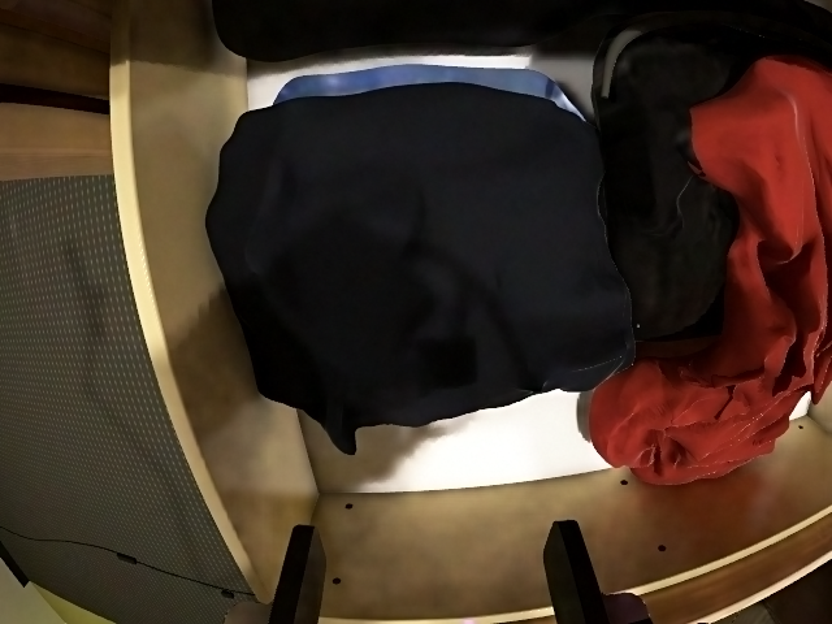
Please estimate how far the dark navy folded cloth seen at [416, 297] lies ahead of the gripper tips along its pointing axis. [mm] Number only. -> 118
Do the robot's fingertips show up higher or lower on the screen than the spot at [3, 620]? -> higher
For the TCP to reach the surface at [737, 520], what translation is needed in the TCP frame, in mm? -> 260 right; 143 down; 69 forward
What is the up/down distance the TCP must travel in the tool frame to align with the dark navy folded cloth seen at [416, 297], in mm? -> 32 up
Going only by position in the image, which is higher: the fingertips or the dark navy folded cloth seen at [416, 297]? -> the dark navy folded cloth seen at [416, 297]
